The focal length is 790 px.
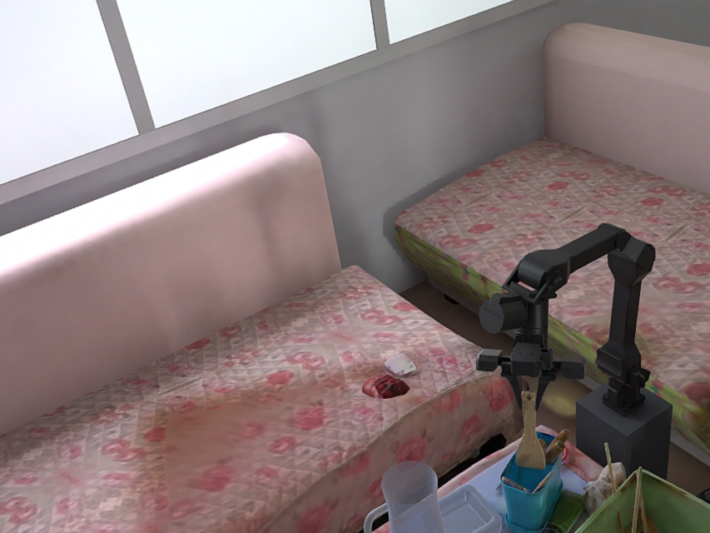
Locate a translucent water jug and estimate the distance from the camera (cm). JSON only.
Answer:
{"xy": [412, 515], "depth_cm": 139.0}

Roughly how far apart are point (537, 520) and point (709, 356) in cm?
77.5

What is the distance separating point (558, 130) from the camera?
302.0 cm

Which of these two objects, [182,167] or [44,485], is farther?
[182,167]

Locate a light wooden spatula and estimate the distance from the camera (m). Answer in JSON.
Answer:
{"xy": [532, 456], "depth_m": 1.490}

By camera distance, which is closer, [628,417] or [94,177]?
[628,417]

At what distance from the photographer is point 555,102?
9.746 ft

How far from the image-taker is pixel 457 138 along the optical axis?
296.0 cm

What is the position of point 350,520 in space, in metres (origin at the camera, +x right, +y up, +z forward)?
(-0.012, -0.596, 1.858)

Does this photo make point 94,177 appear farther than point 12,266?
Yes

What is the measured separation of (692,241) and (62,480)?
1.856 metres

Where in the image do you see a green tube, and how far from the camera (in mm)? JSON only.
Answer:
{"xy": [559, 520], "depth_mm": 1515}

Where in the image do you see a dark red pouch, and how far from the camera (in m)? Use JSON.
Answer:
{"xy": [387, 391], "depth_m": 1.975}

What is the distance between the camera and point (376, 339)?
220.3 cm

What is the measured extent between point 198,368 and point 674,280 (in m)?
1.355

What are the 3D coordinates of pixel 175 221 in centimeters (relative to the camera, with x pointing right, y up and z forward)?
(-48.9, 12.3, 214.1)

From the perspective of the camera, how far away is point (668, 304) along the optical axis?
214.9cm

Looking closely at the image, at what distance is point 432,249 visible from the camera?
8.755 ft

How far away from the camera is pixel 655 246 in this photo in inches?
92.65

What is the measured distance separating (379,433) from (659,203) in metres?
1.281

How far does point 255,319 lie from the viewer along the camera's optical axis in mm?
2372
